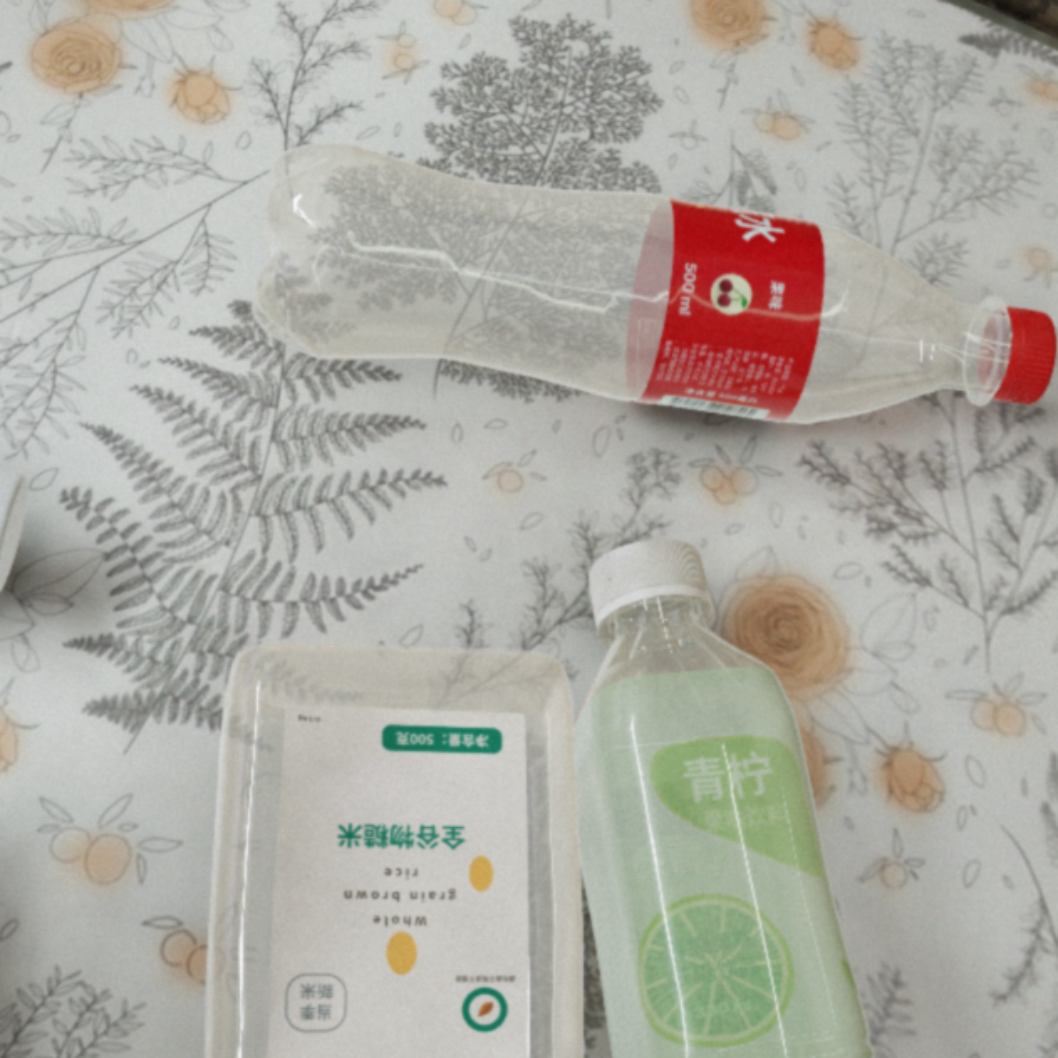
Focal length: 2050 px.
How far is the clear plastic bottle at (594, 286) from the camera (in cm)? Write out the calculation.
Actual size ≈ 22.6 cm
Edge pixels: (261, 240), (1022, 346)
Apparent size = sqrt((1022 - 261)^2 + (346 - 240)^2) = 768 px
Distance from the camera = focal length * actual size / apparent size = 2050 * 22.6 / 768 = 60.3 cm
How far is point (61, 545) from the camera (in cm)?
55.5
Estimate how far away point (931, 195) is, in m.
0.70
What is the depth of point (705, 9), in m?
0.72
